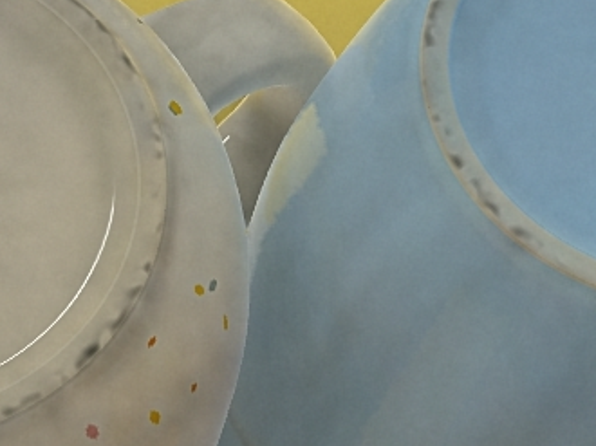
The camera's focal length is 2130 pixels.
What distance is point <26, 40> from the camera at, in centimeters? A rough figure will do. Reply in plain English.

From the lens, point <26, 40> is about 24 cm away.

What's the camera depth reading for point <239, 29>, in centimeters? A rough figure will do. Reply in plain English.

The distance between the lens and point <239, 29> is 27 cm.

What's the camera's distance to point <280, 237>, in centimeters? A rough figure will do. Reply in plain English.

Relative to the camera, point <280, 237> sits at a depth of 26 cm.

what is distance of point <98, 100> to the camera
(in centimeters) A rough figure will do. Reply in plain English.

Point <98, 100> appears at a camera distance of 24 cm.

